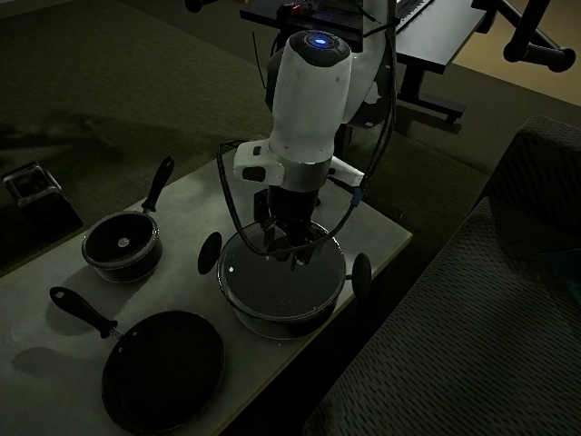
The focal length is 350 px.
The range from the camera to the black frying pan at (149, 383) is 60.4 centimetres.
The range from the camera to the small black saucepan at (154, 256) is 73.6 centimetres.
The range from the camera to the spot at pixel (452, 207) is 149.5 centimetres.
